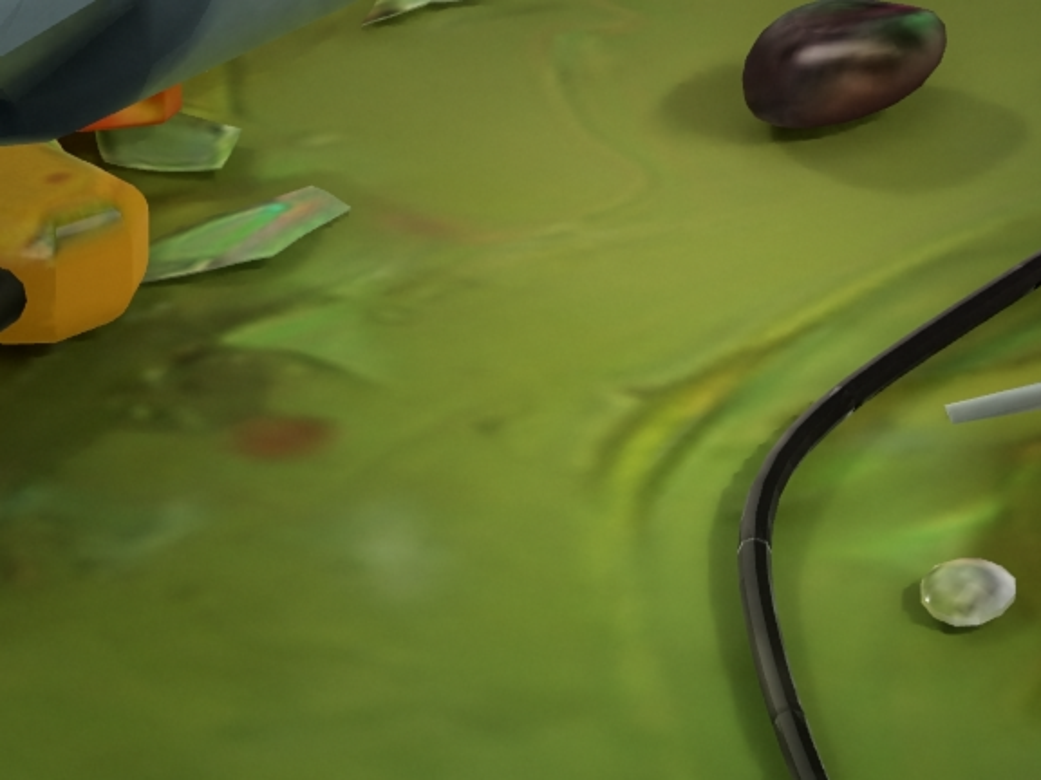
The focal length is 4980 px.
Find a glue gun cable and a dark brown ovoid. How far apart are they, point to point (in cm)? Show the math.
Glue gun cable: pixel (958, 318), depth ≈ 67.6 cm
Dark brown ovoid: pixel (830, 69), depth ≈ 71.7 cm
Difference across the image ≈ 4.0 cm
Depth difference = 71.7 - 67.6 = 4.1 cm
Distance = √(difference across the image² + depth difference²) = √(4.0² + 4.1²) = 5.7 cm
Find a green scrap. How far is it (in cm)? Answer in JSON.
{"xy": [271, 230], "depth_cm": 71.1}
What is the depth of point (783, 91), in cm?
71.8
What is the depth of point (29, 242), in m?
0.679
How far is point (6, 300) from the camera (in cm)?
67.9
